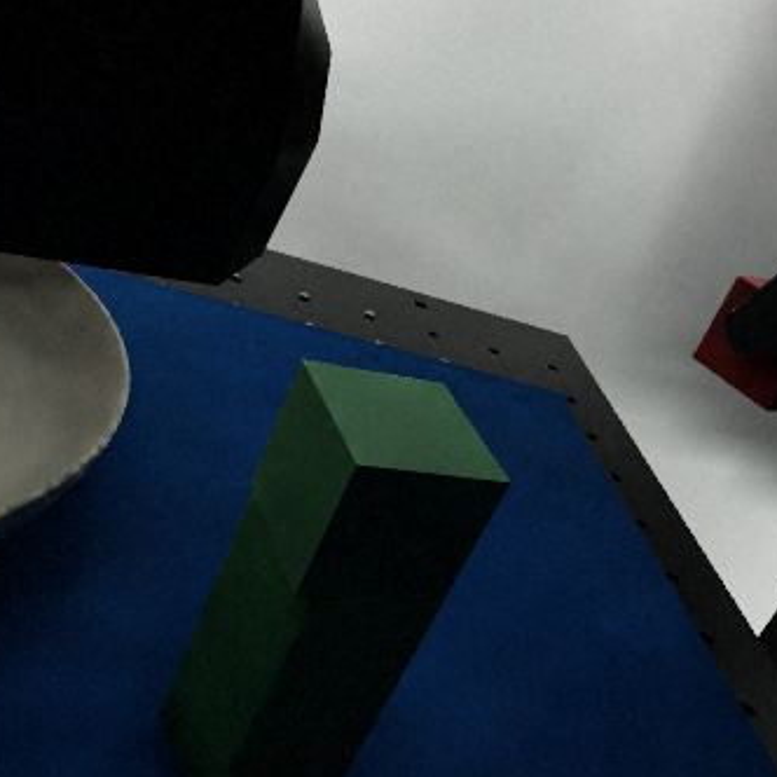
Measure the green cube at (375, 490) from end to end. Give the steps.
Physical size ≈ 4.3 cm
Edges: (255, 470), (493, 510)
Apparent size = √((493 − 255)² + (510 − 470)²) = 241 px
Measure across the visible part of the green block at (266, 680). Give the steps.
Physical size ≈ 3.9 cm
Edges: (192, 638), (367, 738)
Apparent size = √((367 − 192)² + (738 − 638)²) = 202 px
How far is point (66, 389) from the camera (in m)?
0.290
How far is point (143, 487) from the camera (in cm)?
28.0
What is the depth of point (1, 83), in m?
0.082
